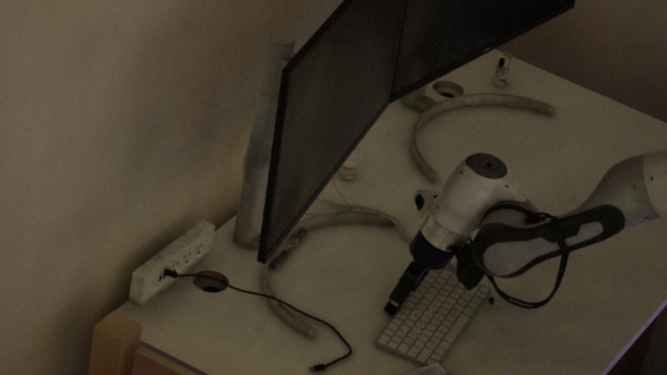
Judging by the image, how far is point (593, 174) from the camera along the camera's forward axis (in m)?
4.579

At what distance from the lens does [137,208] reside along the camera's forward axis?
392.5cm

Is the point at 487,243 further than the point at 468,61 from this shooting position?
No

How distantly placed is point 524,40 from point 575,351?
1219 millimetres

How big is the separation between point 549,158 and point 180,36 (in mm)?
1065

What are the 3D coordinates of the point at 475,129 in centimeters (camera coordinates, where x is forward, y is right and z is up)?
(464.6, 28.3, 11.6)

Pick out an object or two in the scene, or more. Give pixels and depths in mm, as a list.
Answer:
- desk toy (505, 67): 4778 mm
- white power strip (152, 275): 3937 mm
- monitor (453, 39): 4390 mm
- black cable (316, 368): 3905 mm

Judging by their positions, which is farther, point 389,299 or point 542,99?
point 542,99

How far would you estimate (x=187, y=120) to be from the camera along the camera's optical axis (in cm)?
395.7

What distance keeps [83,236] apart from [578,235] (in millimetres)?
813

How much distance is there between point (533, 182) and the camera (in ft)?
14.817

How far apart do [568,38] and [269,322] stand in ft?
4.463

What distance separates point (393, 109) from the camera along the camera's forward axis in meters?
4.658

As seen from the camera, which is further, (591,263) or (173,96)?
(591,263)

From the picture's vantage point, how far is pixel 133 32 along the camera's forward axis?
3.643m

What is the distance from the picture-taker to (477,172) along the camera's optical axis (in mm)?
3892

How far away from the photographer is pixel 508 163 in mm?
4559

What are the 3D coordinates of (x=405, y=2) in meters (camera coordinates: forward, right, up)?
(4.190, 0.130, 0.333)
